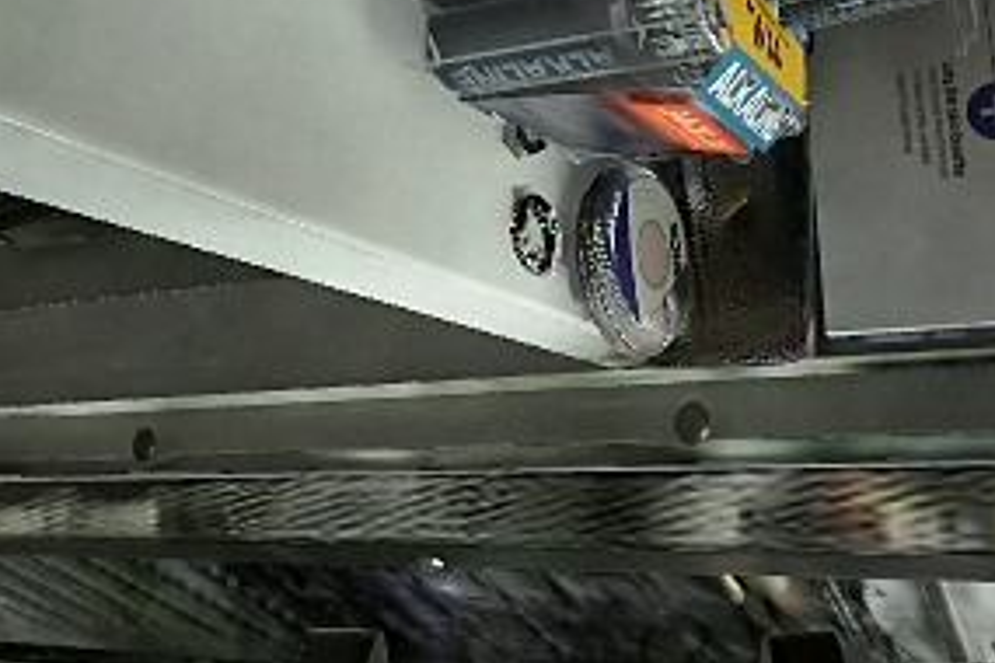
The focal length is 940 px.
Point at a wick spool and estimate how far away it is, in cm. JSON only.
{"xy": [637, 218], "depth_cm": 20.5}
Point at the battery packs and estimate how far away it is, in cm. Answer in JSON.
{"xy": [549, 12], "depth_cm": 13.2}
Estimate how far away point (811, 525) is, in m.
0.197
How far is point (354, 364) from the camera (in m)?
0.289
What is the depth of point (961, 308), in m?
0.185
